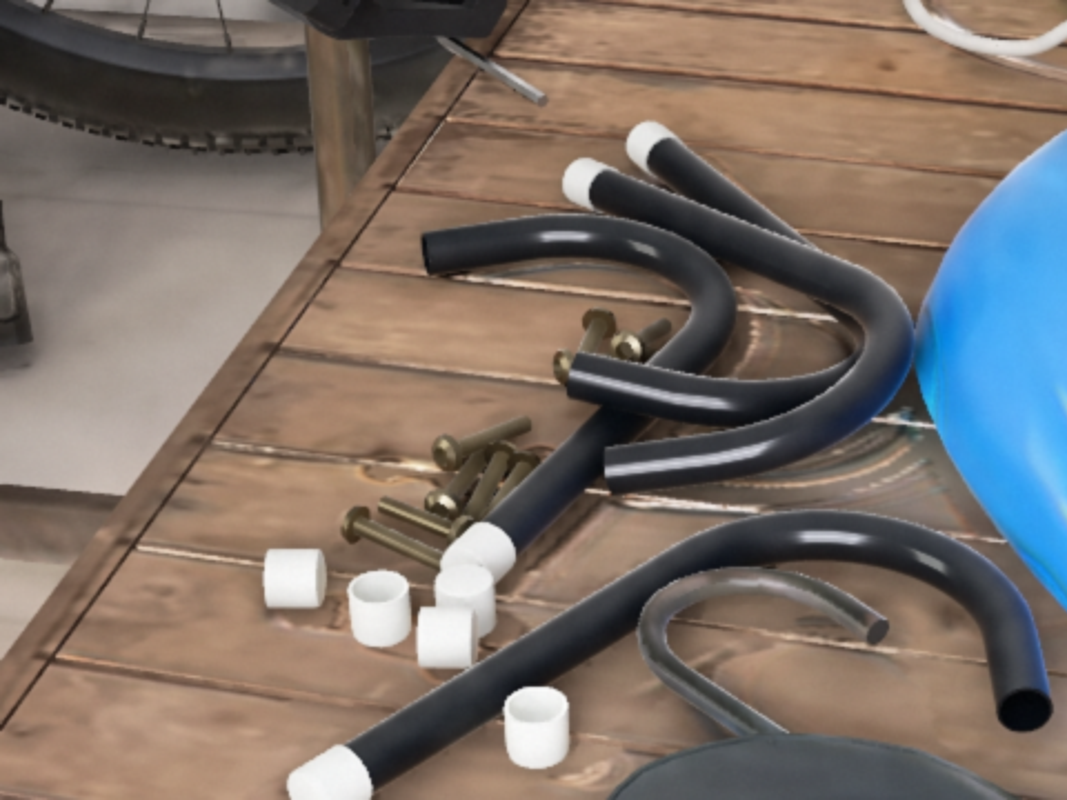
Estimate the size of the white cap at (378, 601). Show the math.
Actual span ≈ 1.9 cm
Endpoints: (376, 571), (383, 646)
Span in the image = √((383 − 376)² + (646 − 571)²) = 75 px
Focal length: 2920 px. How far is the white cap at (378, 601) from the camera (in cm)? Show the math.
Depth = focal length × actual span ÷ span in the image = 2920 × 1.9 ÷ 75 = 74.0 cm
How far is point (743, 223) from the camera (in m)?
0.834
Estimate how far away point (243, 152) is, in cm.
165.4
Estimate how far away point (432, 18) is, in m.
0.945
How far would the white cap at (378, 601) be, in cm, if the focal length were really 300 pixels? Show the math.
Depth = focal length × actual span ÷ span in the image = 300 × 1.9 ÷ 75 = 7.6 cm
